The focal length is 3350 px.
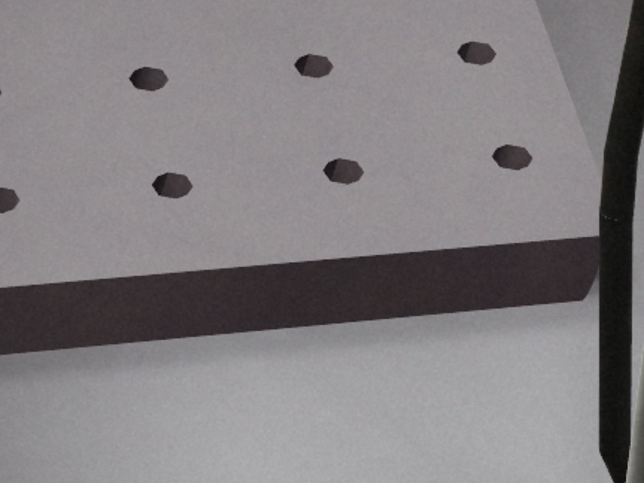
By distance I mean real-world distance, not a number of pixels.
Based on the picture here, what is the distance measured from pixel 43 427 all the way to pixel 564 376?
0.074 meters

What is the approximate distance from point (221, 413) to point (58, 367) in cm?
2.5

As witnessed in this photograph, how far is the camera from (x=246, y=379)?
1.555 ft

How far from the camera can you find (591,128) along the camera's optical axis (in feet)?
1.705

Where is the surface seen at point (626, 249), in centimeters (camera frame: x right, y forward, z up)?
(3.8, 42.0, -0.1)

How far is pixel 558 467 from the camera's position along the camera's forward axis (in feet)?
1.517

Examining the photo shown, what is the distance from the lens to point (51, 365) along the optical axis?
47.5 centimetres

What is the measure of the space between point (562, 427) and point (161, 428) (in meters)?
0.056

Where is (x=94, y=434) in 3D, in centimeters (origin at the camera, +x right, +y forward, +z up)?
(-3.2, 46.4, -2.7)

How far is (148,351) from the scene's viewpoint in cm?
47.8

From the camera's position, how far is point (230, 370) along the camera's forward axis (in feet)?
1.559

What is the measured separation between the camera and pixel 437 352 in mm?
480

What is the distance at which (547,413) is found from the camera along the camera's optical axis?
0.471 meters

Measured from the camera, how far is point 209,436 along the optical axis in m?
0.465

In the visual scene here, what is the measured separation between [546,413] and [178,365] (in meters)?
0.053

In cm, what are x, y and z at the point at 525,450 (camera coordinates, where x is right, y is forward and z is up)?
(2.8, 46.5, -2.9)
